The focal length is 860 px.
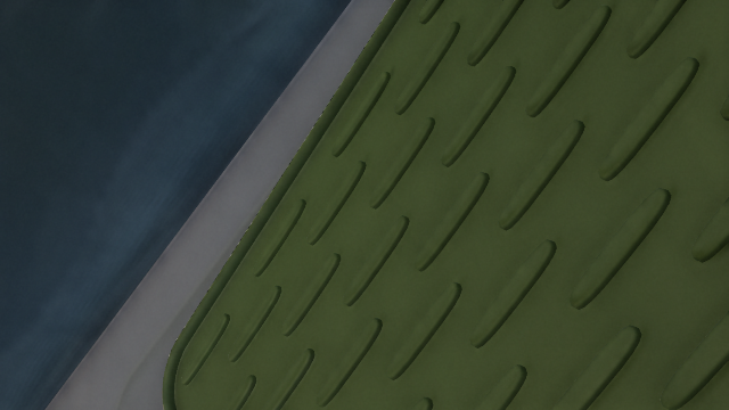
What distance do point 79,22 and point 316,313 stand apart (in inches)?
6.40

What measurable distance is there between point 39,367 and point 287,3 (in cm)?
26.5

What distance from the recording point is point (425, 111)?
0.32 meters

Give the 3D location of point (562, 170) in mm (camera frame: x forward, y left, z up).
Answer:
(263, -61, 11)

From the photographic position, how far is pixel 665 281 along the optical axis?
0.737 ft

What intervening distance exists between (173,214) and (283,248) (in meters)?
0.12

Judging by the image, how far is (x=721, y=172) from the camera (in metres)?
0.22

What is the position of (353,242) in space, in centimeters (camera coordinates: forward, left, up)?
(33.1, 0.4, -1.4)

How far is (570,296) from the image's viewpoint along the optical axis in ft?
0.81

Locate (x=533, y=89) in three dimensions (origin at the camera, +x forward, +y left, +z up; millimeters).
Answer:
(282, -56, 38)

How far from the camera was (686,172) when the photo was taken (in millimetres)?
230

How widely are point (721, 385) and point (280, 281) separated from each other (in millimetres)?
197

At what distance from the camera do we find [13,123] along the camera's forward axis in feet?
1.27

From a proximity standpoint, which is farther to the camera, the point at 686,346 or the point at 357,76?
the point at 357,76

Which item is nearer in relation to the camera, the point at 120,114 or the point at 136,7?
the point at 136,7

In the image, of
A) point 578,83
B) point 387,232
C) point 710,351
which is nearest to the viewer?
point 710,351

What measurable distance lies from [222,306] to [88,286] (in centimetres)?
11.4

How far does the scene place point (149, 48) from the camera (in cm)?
38.4

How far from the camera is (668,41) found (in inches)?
9.73

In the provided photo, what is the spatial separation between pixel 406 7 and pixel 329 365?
148 millimetres

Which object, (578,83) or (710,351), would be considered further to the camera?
(578,83)

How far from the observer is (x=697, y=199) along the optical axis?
0.738 feet

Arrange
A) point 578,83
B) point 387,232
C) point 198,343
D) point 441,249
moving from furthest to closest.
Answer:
point 198,343 → point 387,232 → point 441,249 → point 578,83
